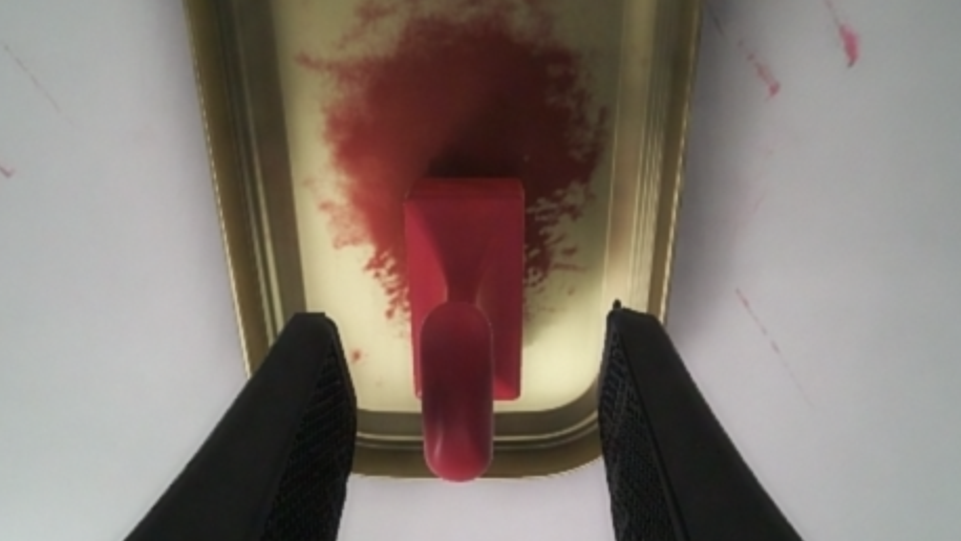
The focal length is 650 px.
* **L/R of the spot at pixel x=288, y=5 w.r.t. gripper:** Left.
* **gripper nearer the spot at pixel x=934, y=286 vs the spot at pixel x=351, y=93:** The spot at pixel x=351, y=93.
* **fingers to the spot at pixel x=288, y=5 forward along the gripper's axis:** 6 cm.
